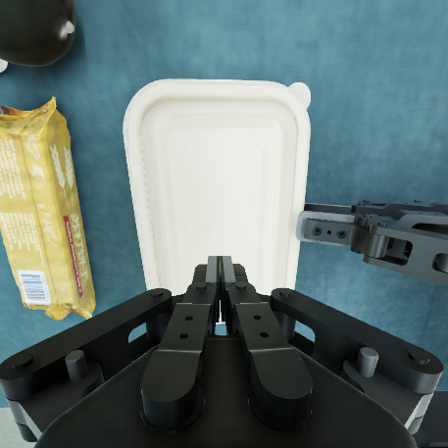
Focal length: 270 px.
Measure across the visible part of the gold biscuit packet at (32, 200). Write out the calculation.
Real span ≈ 19.3 cm
Endpoints: (17, 109), (52, 318)
Span in pixels = √((52 − 17)² + (318 − 109)²) = 212 px
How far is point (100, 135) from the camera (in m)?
0.237
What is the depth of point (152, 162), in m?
0.182
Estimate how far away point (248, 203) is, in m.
0.198
